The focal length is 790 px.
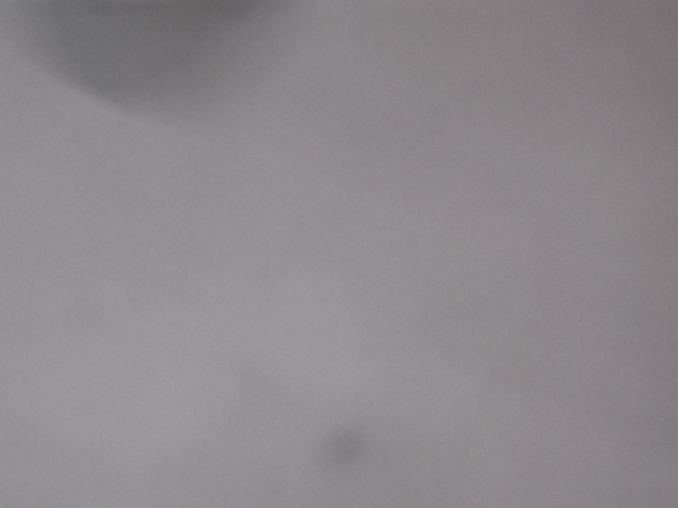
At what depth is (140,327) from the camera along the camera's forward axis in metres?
0.243

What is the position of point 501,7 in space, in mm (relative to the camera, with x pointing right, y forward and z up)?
(46, 223, 70)

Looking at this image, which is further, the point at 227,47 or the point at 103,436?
the point at 103,436

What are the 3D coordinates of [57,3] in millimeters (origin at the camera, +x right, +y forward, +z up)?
(-77, 216, 69)

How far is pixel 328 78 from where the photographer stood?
225 millimetres

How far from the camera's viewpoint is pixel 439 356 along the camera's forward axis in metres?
0.251

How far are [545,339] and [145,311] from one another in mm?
125

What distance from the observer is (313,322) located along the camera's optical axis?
245mm

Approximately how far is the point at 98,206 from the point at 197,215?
0.095 ft

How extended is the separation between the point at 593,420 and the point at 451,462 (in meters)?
0.049

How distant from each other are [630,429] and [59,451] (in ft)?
0.611

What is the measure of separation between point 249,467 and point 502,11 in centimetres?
16.1

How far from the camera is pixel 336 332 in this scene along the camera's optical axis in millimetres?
247

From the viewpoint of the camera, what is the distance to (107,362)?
24.5 cm

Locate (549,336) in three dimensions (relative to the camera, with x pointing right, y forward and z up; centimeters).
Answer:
(6.7, 25.1, -2.6)

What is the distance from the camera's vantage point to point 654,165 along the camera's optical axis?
23.7 cm

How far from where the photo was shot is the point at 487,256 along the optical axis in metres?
0.242

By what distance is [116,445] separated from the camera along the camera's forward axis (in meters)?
0.253

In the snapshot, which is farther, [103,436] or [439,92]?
[103,436]

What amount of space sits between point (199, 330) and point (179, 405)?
0.026m
